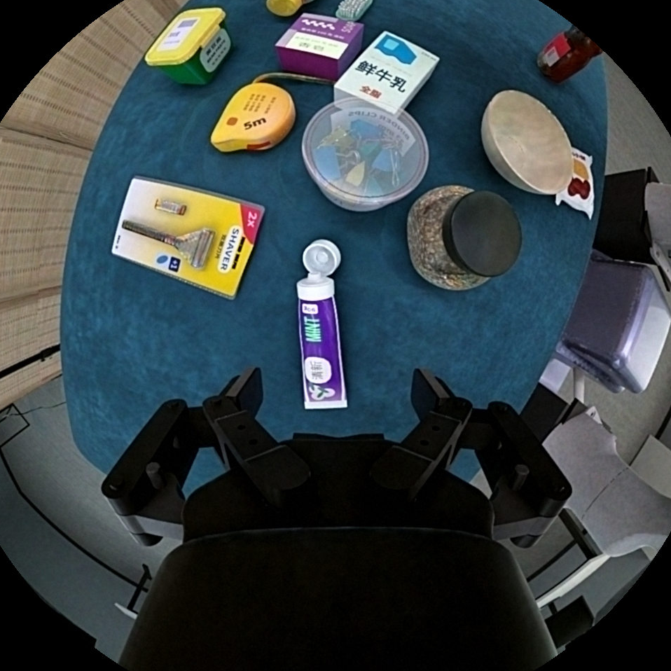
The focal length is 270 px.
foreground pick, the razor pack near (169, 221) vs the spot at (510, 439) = The spot at (510, 439).
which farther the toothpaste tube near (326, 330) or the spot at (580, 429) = The spot at (580, 429).
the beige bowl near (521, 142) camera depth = 8.1 inches.
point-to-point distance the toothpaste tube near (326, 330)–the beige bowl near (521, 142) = 12.5 inches.
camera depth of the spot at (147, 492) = 2.3 inches.
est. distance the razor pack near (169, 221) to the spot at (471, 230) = 11.3 inches.
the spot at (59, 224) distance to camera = 17.5 inches.
